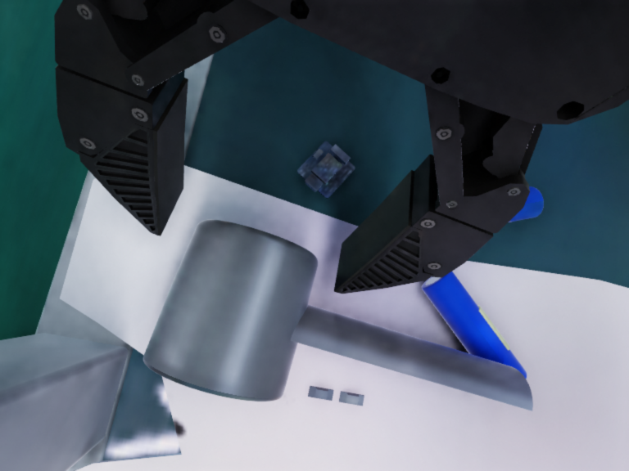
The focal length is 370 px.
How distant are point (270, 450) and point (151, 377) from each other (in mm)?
71

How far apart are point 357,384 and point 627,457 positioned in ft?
0.546

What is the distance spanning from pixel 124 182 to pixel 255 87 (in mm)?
115

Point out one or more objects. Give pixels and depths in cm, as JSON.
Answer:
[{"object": "small square electronic module", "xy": [323, 159], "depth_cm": 21.1}]

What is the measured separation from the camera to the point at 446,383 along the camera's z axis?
0.160m

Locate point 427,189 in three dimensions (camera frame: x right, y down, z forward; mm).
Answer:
(36, -15, 118)

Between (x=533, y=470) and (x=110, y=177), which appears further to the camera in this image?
(x=533, y=470)

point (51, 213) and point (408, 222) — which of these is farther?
point (51, 213)

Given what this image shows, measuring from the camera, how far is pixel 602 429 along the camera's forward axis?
0.701 ft

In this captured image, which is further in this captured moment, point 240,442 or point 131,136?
point 240,442

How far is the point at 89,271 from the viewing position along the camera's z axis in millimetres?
188

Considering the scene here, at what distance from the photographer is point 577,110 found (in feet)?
0.202

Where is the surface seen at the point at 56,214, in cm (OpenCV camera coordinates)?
(-13.8, -1.1, 19.7)

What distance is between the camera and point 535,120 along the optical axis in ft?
0.207

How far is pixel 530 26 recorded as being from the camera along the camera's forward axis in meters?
0.051

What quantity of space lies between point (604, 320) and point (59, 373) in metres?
0.281

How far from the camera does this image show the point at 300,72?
0.223 m

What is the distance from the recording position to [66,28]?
8.2 cm
